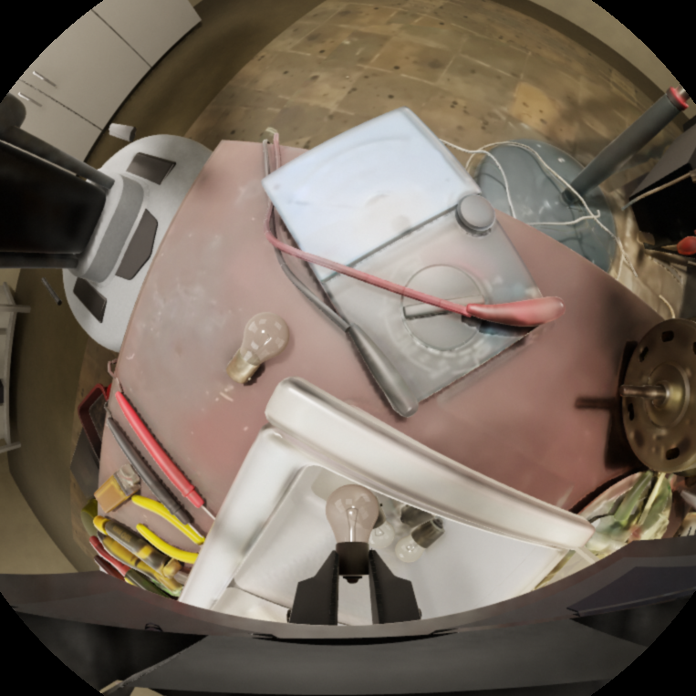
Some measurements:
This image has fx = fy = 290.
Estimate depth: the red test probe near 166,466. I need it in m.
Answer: 0.171 m
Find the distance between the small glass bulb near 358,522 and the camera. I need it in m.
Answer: 0.112 m
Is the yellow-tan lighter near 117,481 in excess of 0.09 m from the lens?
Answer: yep
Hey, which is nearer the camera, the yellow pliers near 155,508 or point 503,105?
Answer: the yellow pliers near 155,508
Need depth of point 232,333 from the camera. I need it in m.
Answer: 0.171 m
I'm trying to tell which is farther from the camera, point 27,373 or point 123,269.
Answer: point 27,373
